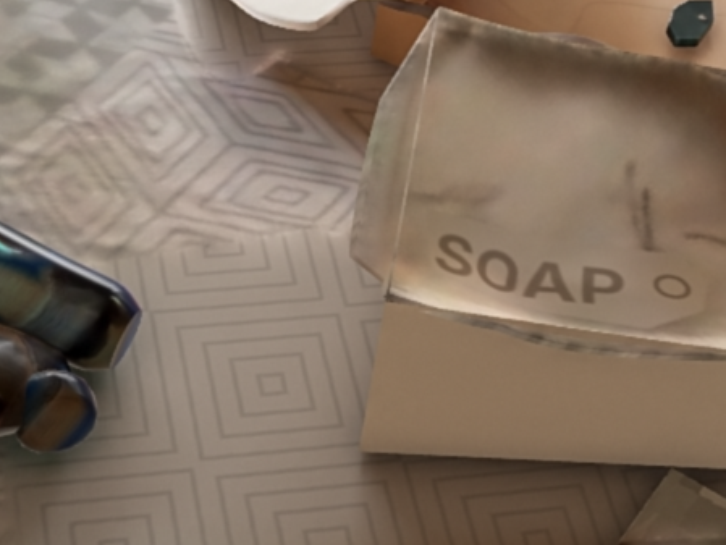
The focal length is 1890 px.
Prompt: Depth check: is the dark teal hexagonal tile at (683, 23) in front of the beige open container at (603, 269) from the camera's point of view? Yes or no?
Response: no

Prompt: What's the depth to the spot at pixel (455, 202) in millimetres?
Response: It's roughly 631 mm from the lens.

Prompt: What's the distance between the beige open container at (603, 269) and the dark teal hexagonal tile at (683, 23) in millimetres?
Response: About 218 mm.

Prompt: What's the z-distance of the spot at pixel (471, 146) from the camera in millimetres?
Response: 643 mm or so.

